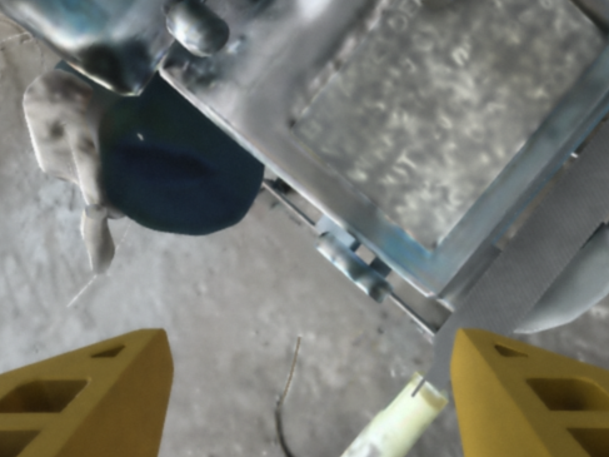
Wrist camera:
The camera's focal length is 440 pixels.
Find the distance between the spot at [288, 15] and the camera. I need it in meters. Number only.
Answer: 0.210
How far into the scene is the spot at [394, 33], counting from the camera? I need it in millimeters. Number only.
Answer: 202
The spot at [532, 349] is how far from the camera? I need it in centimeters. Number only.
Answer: 8.0
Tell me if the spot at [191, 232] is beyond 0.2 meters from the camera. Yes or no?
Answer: Yes
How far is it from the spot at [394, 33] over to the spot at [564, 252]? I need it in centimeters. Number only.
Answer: 14.6
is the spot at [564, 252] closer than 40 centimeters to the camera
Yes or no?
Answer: Yes
